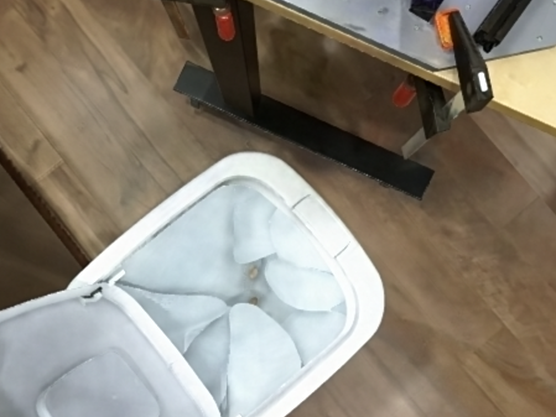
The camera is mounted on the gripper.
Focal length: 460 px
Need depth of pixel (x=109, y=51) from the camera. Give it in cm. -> 122.6 cm
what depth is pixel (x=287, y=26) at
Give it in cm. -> 124.6 cm
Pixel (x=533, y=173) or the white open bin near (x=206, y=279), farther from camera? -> pixel (x=533, y=173)
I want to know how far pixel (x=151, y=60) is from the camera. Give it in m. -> 1.226 m
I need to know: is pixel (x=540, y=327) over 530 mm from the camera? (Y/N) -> Y
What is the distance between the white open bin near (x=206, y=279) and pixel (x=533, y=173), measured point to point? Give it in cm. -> 89.9 cm
